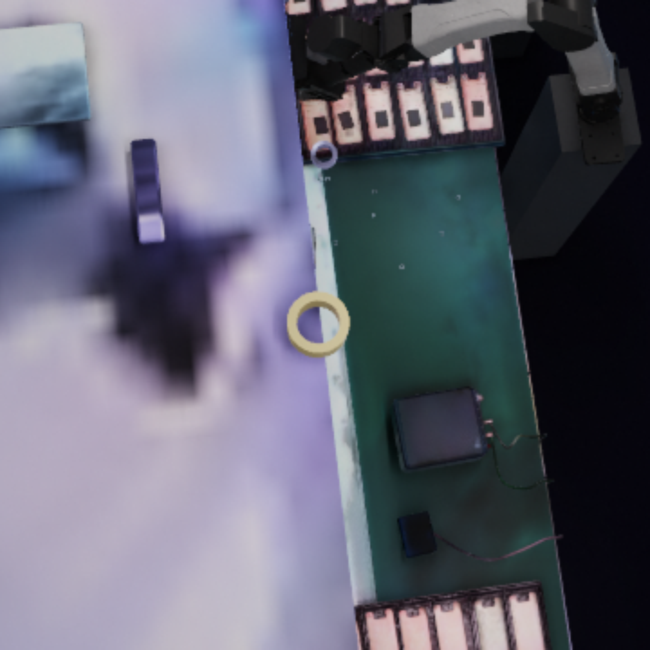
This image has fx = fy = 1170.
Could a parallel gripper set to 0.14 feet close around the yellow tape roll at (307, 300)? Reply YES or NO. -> NO
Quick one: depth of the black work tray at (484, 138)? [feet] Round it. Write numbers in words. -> seven feet
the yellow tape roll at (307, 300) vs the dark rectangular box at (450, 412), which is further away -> the dark rectangular box
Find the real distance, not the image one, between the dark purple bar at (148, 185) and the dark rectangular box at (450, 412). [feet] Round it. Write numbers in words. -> two feet
